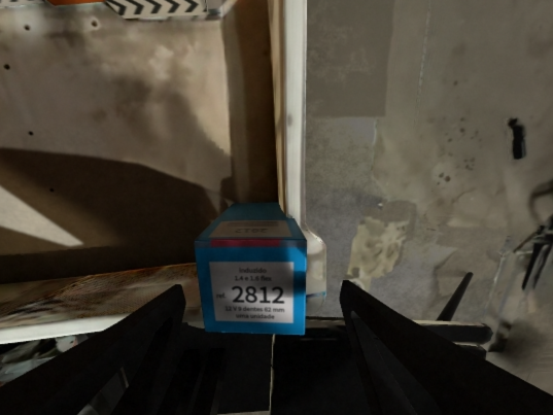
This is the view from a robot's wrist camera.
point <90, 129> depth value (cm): 21.4
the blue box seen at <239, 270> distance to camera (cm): 11.4
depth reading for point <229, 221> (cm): 15.0
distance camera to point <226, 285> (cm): 11.6
